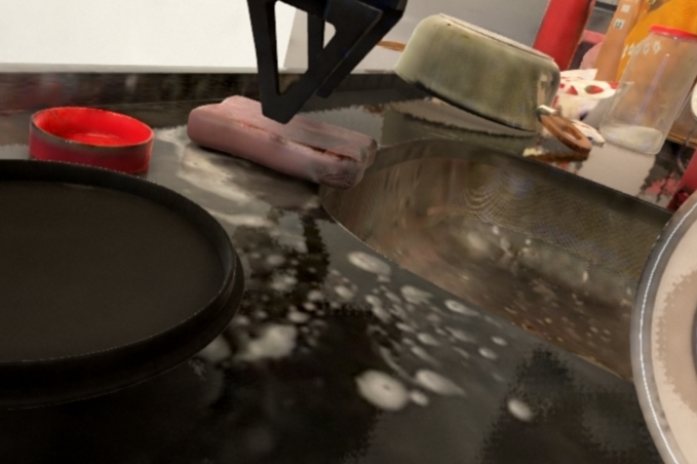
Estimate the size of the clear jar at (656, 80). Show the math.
Actual span ≈ 16.1 cm
Edges: (627, 147), (676, 37)
Span in pixels = √((676 − 627)² + (147 − 37)²) = 120 px
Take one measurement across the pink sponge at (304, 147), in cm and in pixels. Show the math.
Actual span ≈ 10.8 cm
Edges: (191, 112), (367, 167)
Span in pixels = √((367 − 191)² + (167 − 112)²) = 184 px
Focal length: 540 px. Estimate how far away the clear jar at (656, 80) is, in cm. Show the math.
Depth = focal length × actual span ÷ span in pixels = 540 × 16.1 ÷ 120 = 72.5 cm
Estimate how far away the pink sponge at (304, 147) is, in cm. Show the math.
Depth = focal length × actual span ÷ span in pixels = 540 × 10.8 ÷ 184 = 31.7 cm
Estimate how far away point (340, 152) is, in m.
0.310
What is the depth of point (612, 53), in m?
1.000
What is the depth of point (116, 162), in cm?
25.1
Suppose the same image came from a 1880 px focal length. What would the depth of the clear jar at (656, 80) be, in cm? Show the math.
Depth = focal length × actual span ÷ span in pixels = 1880 × 16.1 ÷ 120 = 252.2 cm
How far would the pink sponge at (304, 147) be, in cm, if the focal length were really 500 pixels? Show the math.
Depth = focal length × actual span ÷ span in pixels = 500 × 10.8 ÷ 184 = 29.3 cm
